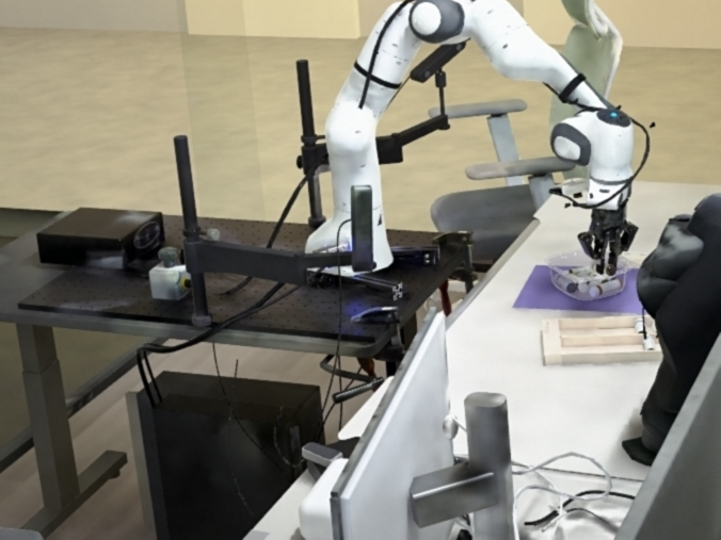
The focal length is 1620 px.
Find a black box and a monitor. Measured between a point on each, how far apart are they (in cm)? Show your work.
Black box: pixel (144, 230), depth ≈ 398.6 cm
Monitor: pixel (402, 463), depth ≈ 222.6 cm
Offset in the image plane ≈ 62.7 cm
Depth offset = 398.6 − 222.6 = 176.0 cm
Distance = √(offset in the image plane² + depth offset²) = √(62.7² + 176.0²) = 186.8 cm
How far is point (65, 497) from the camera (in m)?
4.30
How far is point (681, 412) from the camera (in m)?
2.20
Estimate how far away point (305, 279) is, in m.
3.33
